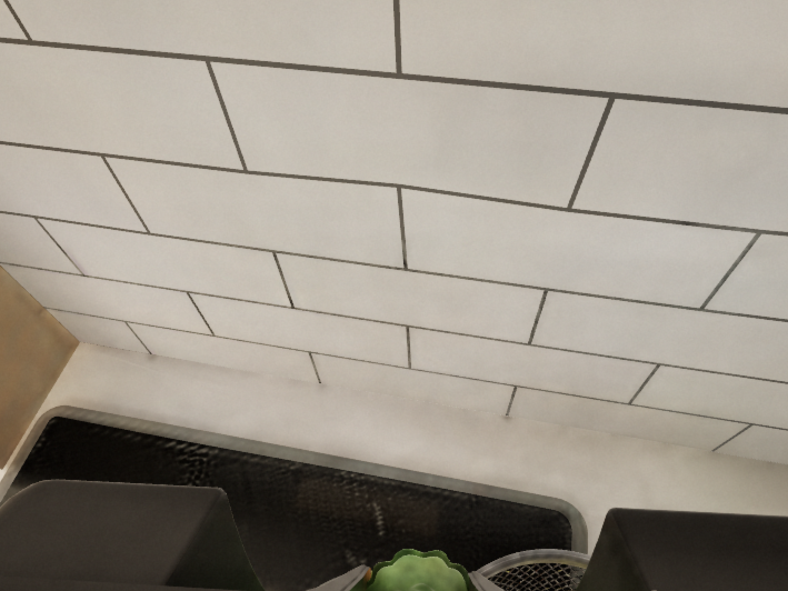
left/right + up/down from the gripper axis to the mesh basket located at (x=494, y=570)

2.6 cm to the right / 2.7 cm down

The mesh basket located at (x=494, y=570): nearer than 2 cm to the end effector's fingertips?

No

